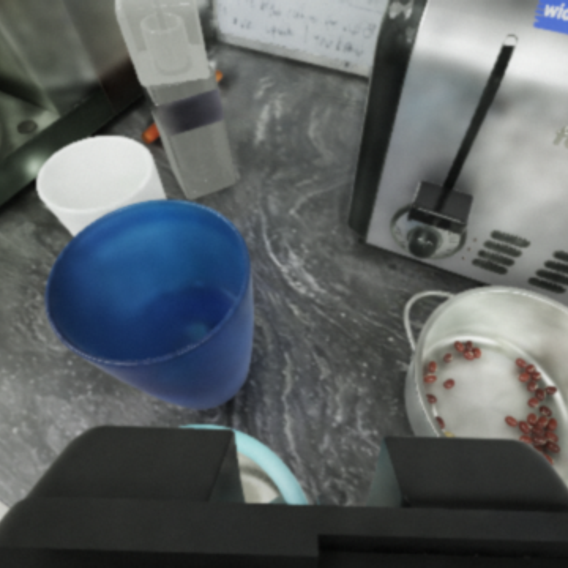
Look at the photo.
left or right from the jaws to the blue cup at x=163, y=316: left
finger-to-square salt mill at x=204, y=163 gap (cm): 27
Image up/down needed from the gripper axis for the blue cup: up
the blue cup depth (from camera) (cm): 25
